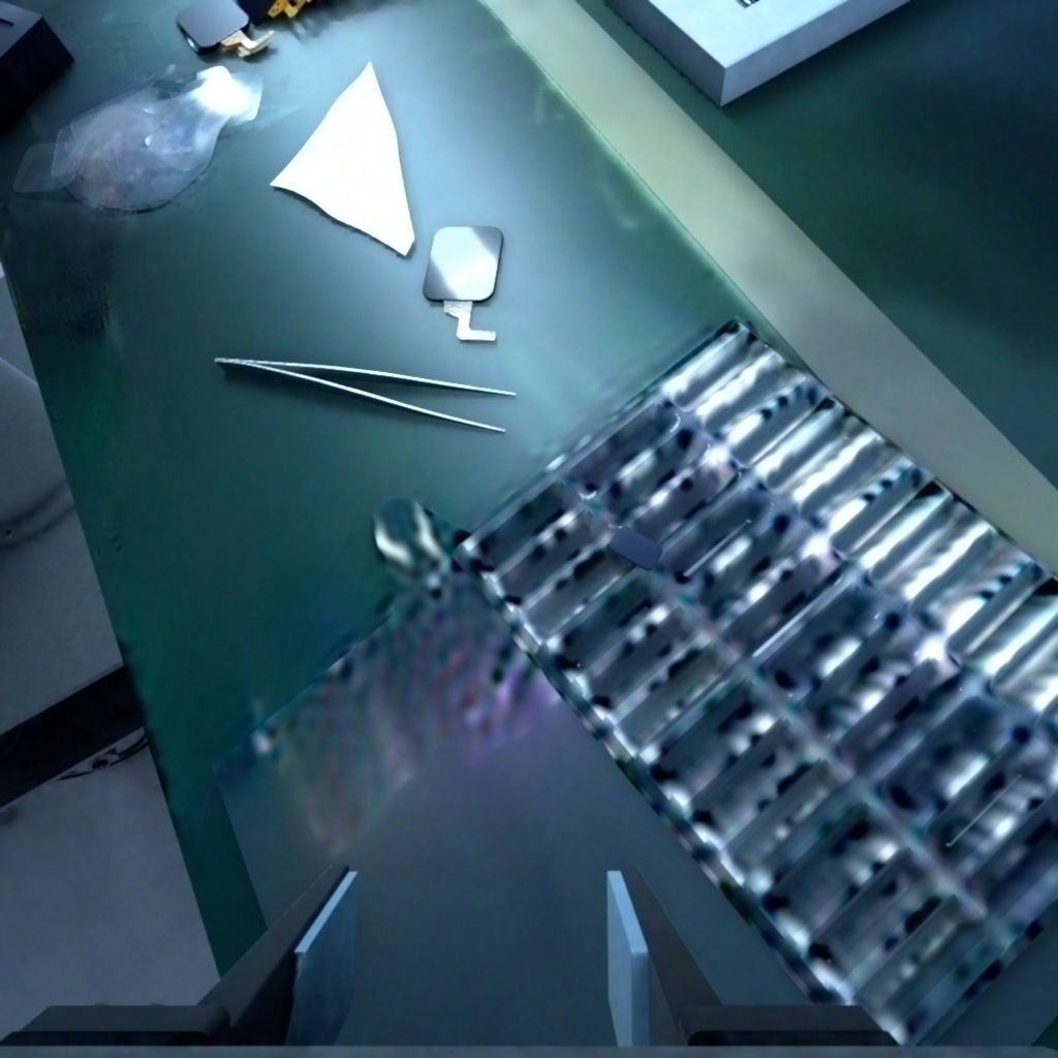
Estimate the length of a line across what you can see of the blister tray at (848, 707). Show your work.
True span ≈ 16.1 cm
Opposite edges: (661, 819), (1008, 534)
Apparent span = √((1008 - 661)² + (819 - 534)²) = 449 px
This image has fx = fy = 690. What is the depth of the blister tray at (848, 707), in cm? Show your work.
Depth = focal length × true span / apparent span = 690 × 16.1 / 449 = 24.7 cm
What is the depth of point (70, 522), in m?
0.70
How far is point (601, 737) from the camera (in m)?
0.25
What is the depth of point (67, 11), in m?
0.45
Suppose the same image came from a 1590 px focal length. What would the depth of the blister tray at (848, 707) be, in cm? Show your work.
Depth = focal length × true span / apparent span = 1590 × 16.1 / 449 = 57.0 cm
